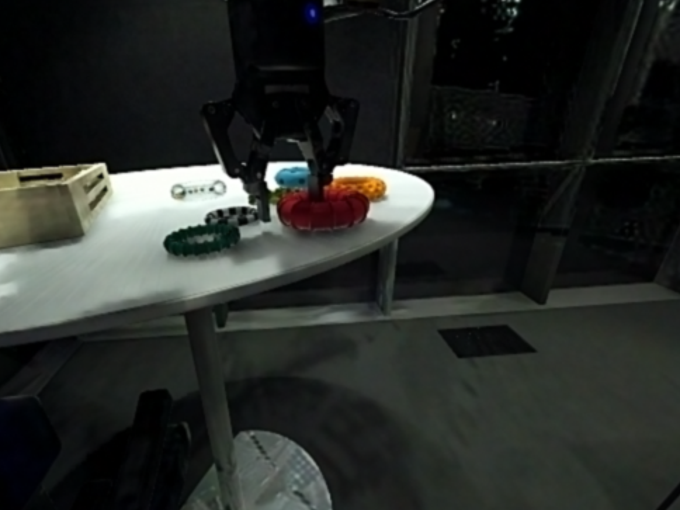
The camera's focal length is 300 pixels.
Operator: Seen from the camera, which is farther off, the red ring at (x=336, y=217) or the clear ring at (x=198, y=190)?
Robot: The clear ring.
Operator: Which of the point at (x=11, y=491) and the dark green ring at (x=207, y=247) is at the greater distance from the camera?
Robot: The dark green ring at (x=207, y=247).
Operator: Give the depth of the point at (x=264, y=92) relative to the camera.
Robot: 9.3 inches.
